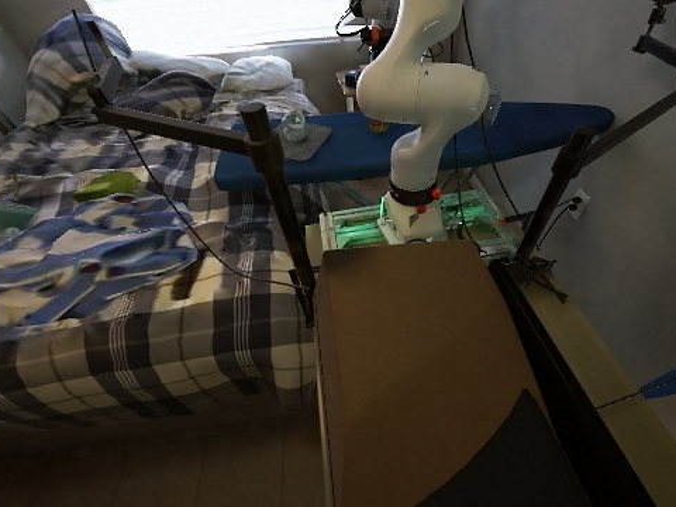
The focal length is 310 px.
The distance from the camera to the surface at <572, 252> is one hundred twenty-seven centimetres.
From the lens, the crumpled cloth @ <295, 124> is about one hundred five centimetres away.
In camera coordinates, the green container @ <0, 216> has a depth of one hundred sixteen centimetres.
